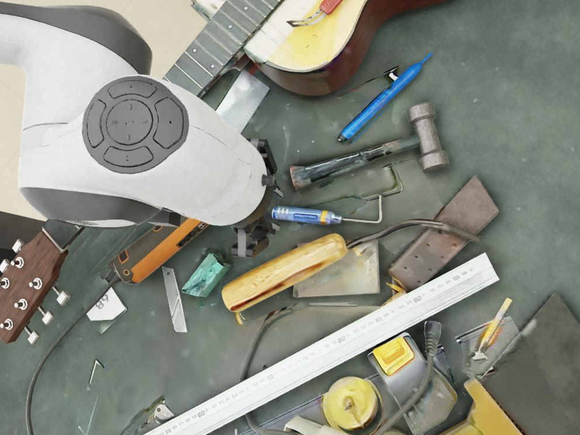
What's the camera's distance to the spot at 128,242? Tell me briefly.
784 millimetres.
Measured from the camera, is the spot at 50,431 farther than the yellow wheel at 354,398? Write 1 for yes and 0 for no.
1
How far off is the spot at 235,225 from the spot at 50,431? Tell me briefly.
That's roughly 435 millimetres.
